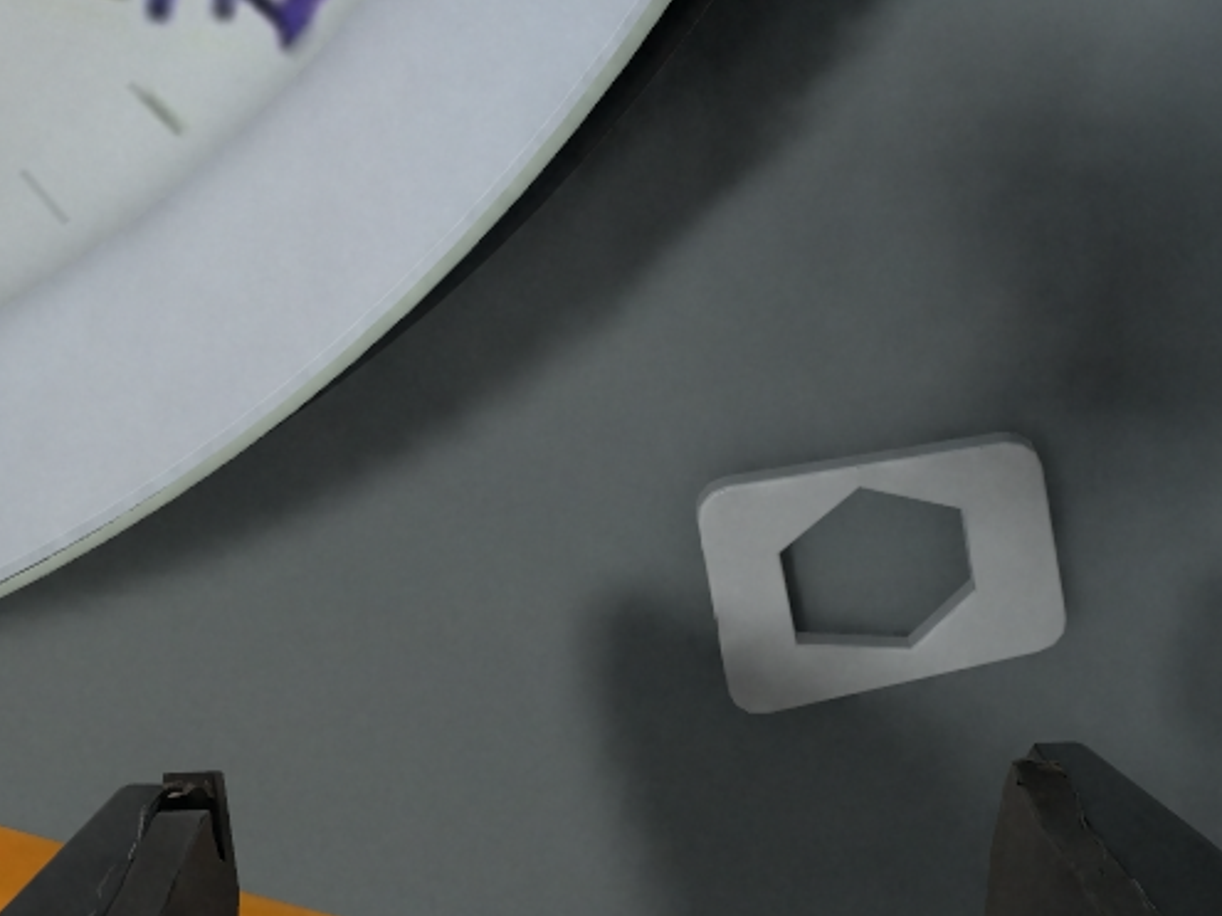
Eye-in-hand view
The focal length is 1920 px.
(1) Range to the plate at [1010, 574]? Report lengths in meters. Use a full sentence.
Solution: The plate at [1010, 574] has a depth from the camera of 0.168 m.
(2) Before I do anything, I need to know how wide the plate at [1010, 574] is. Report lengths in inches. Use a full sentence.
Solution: The true width of the plate at [1010, 574] is 1.2 in.
